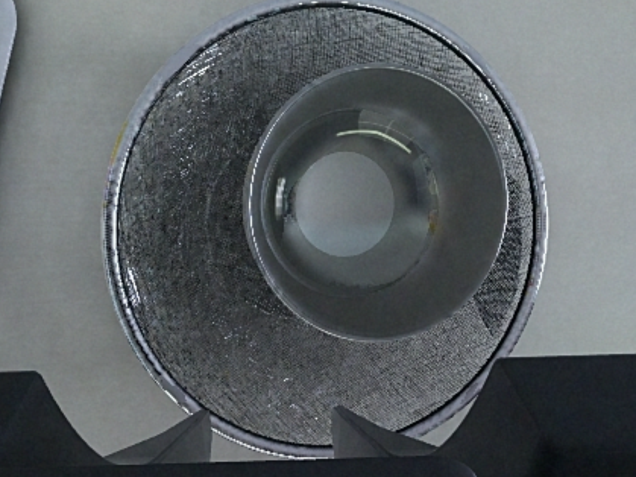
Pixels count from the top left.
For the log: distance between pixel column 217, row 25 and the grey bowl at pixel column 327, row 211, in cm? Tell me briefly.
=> ~11.2 centimetres
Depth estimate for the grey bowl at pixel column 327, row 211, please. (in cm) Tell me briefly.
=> The depth is 29.2 centimetres.
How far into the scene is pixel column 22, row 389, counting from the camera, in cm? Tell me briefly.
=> I'd say 4.7 centimetres.
